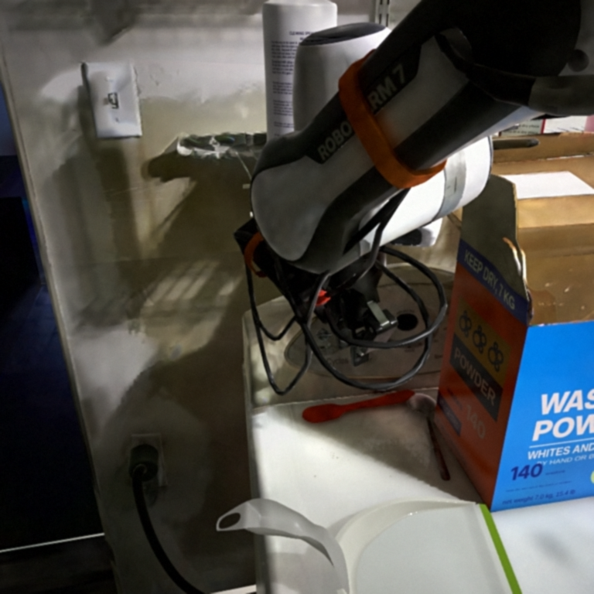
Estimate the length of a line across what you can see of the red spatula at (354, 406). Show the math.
True size: about 15.8 cm
Opposite edges: (302, 416), (411, 397)
Apparent size = sqrt((411 - 302)^2 + (416 - 397)^2) = 111 px
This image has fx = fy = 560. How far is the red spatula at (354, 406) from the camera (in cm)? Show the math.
Depth = focal length * true size / apparent size = 560 * 15.8 / 111 = 79.7 cm
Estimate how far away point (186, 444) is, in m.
1.234
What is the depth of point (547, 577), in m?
0.551
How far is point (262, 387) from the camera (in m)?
0.797
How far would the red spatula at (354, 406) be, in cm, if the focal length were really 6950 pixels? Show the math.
Depth = focal length * true size / apparent size = 6950 * 15.8 / 111 = 989.3 cm
